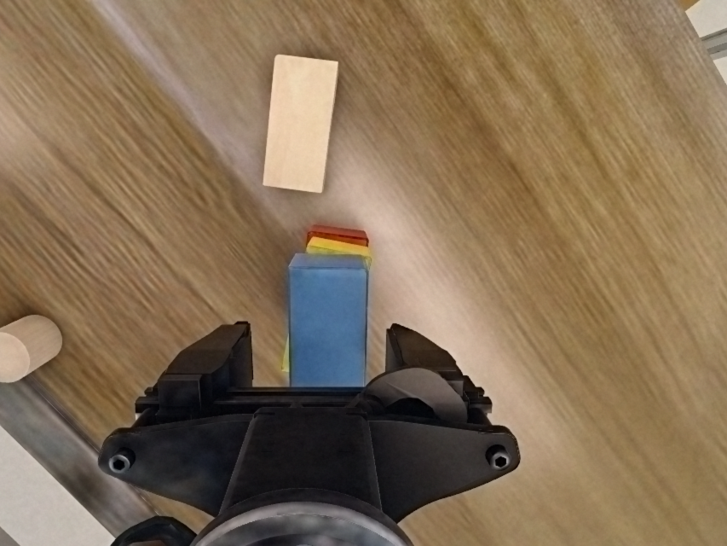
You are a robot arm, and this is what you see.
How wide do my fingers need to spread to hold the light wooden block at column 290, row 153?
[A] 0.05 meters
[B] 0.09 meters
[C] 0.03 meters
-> [C] 0.03 meters
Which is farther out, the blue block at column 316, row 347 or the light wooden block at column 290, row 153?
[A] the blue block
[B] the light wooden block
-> [B] the light wooden block
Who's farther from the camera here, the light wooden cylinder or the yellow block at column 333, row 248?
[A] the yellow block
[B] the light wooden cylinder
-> [B] the light wooden cylinder
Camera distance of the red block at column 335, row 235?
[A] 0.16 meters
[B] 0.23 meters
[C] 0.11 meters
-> [B] 0.23 meters
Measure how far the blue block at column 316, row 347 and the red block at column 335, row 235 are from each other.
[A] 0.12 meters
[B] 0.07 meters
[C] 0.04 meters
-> [B] 0.07 meters
